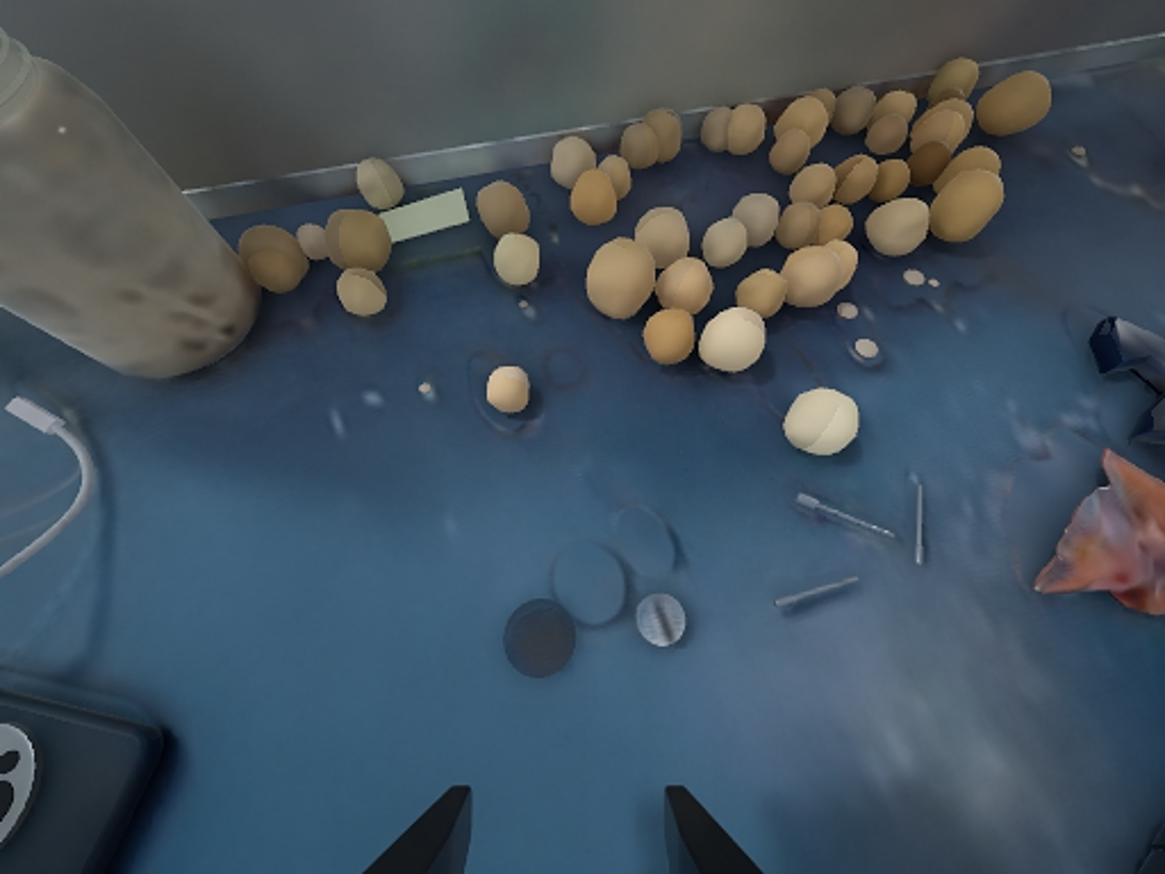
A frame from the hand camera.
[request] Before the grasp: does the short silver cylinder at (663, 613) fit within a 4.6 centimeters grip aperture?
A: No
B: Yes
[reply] B: Yes
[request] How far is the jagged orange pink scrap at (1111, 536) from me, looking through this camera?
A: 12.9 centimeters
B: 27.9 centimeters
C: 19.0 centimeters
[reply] C: 19.0 centimeters
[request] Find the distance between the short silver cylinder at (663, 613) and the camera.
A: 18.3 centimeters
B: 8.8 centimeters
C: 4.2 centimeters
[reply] A: 18.3 centimeters
